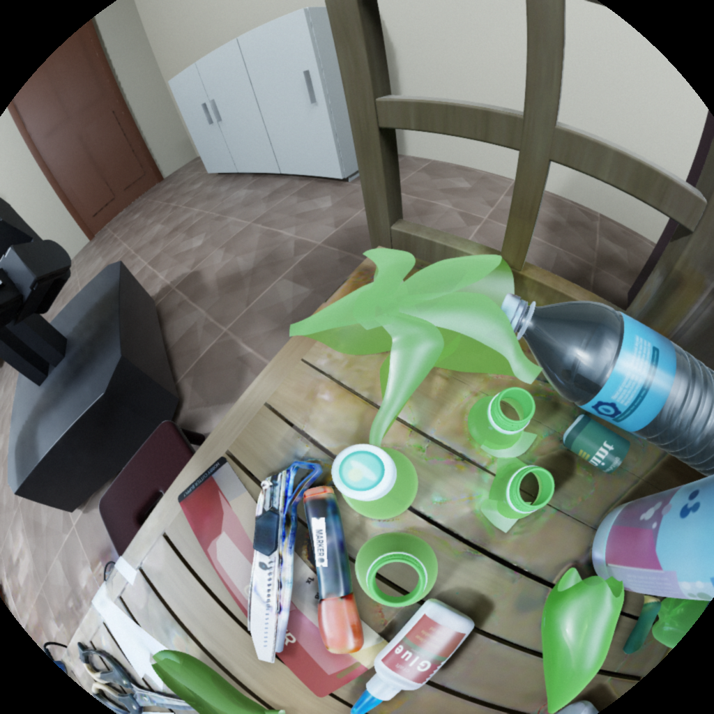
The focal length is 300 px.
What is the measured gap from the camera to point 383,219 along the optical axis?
0.286m

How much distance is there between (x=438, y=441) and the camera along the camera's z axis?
0.660 feet

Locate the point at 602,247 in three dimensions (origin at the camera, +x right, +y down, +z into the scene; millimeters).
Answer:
(875, -390, 753)

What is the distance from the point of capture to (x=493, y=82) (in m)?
0.722

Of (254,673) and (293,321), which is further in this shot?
(293,321)

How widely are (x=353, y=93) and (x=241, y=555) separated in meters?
0.372

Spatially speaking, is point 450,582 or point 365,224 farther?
point 365,224

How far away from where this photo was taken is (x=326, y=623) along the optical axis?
0.415 ft

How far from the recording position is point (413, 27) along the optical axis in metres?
0.654

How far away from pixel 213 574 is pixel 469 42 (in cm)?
155.3

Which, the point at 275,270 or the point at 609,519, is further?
the point at 275,270

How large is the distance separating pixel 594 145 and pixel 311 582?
341 mm

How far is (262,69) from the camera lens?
2.457ft

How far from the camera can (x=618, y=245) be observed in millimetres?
753

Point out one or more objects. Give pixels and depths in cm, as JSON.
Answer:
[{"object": "white glue bottle", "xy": [410, 671], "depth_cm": 10.0}, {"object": "utility knife", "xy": [275, 576], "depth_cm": 15.1}, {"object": "plastic water bottle", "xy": [586, 335], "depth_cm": 15.0}]

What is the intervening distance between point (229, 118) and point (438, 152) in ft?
3.517

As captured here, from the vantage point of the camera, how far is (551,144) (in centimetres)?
13.0

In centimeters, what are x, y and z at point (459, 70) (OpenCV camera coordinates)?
(41.8, -116.6, 74.8)
